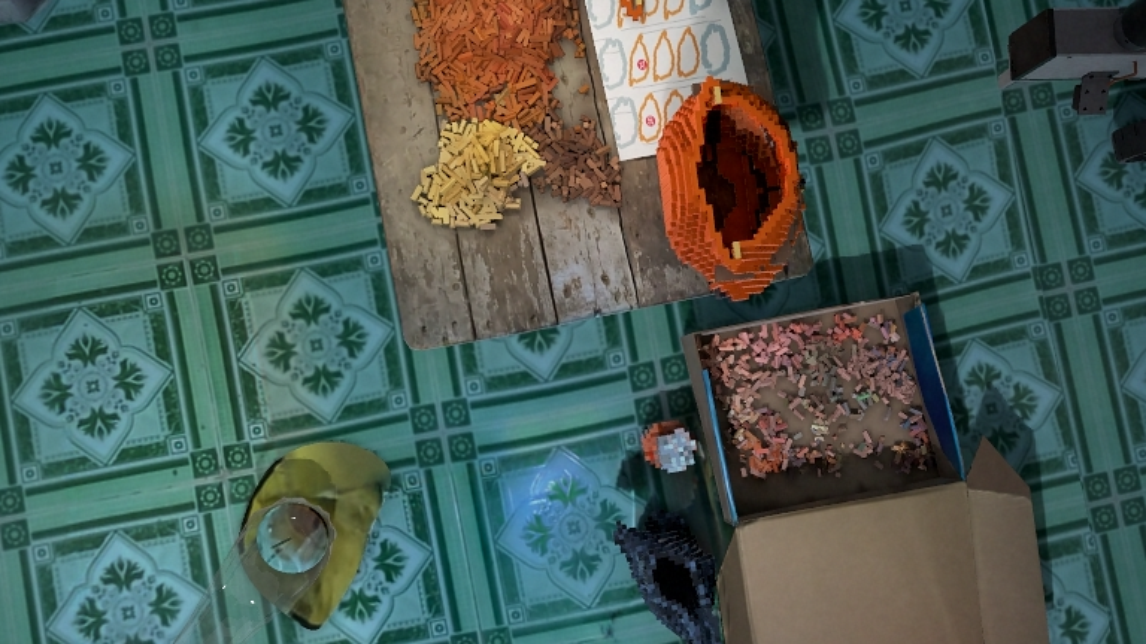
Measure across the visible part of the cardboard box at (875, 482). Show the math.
True span ≈ 40.0 cm
Edge pixels: (720, 504), (1008, 464)
Apparent span = √((1008 − 720)² + (504 − 464)²) = 291 px
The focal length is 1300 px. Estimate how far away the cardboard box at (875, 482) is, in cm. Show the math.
Distance = focal length × true span ÷ apparent span = 1300 × 40.0 ÷ 291 = 178.7 cm
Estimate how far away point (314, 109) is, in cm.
186.8
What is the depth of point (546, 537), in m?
1.83
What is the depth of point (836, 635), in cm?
175.5
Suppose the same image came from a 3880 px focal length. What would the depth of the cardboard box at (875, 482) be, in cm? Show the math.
Distance = focal length × true span ÷ apparent span = 3880 × 40.0 ÷ 291 = 533.3 cm
